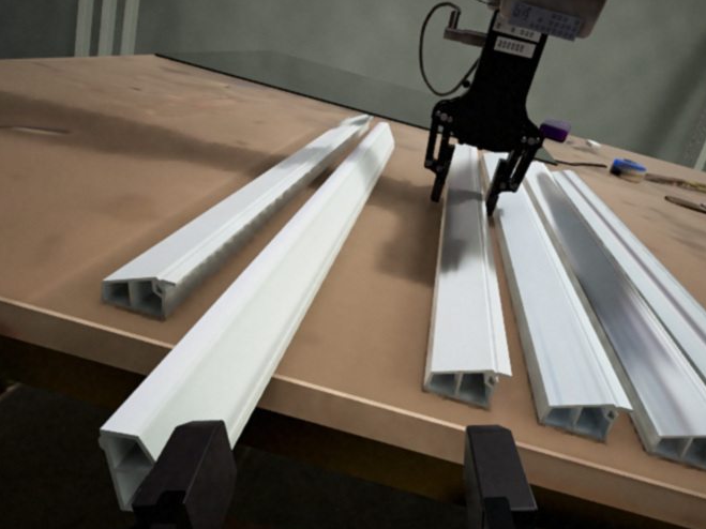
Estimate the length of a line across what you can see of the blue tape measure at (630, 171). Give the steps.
Actual size: about 5.4 cm
Endpoints: (612, 163), (643, 178)
Size in the image = sqrt((643 - 612)^2 + (178 - 163)^2) = 34 px
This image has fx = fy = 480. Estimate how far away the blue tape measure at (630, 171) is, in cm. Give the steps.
Depth = focal length * actual size / size in the image = 480 * 5.4 / 34 = 76.2 cm
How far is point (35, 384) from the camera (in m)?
0.225
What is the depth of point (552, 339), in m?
0.234
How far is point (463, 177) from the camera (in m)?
0.474
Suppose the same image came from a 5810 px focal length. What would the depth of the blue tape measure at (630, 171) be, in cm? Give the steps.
Depth = focal length * actual size / size in the image = 5810 * 5.4 / 34 = 922.8 cm
